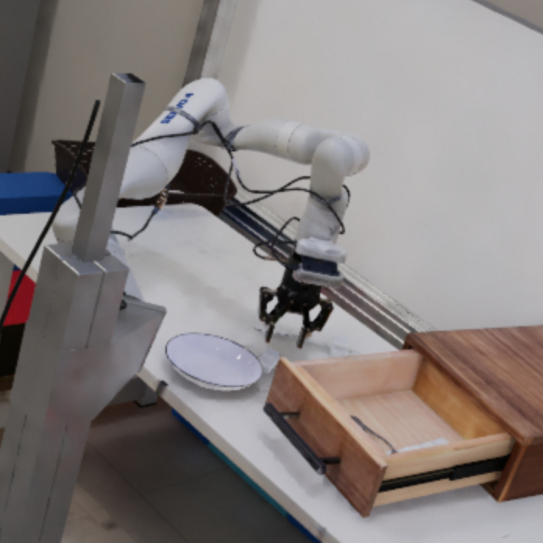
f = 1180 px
**Question:** What's the additional depth of the spot at (156, 139) compared with the spot at (136, 342)? No need to be exact.
**Answer:** 43 cm.

**Question:** What's the additional depth of the spot at (481, 317) compared with the brown wooden box @ (528, 386)? No need to be exact.
**Answer:** 43 cm.

**Question:** What's the additional depth of the spot at (22, 147) compared with the spot at (328, 434)? No need to be exact.
**Answer:** 200 cm.

